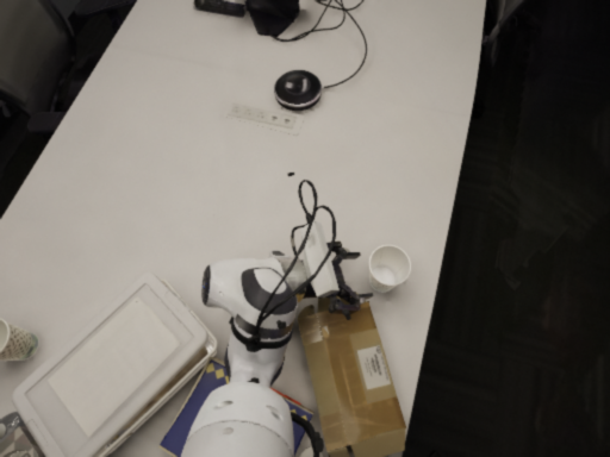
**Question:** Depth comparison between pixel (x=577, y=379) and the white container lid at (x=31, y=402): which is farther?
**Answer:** pixel (x=577, y=379)

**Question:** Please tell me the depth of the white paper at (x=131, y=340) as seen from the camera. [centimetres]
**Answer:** 74.3

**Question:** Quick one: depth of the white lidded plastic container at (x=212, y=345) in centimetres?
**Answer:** 85.5

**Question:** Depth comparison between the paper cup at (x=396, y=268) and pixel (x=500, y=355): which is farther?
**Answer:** pixel (x=500, y=355)

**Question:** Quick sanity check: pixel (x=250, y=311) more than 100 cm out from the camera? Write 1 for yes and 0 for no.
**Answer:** 0

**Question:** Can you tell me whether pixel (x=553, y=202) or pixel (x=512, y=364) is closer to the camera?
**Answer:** pixel (x=512, y=364)

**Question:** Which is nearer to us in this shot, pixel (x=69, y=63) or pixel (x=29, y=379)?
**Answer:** pixel (x=29, y=379)

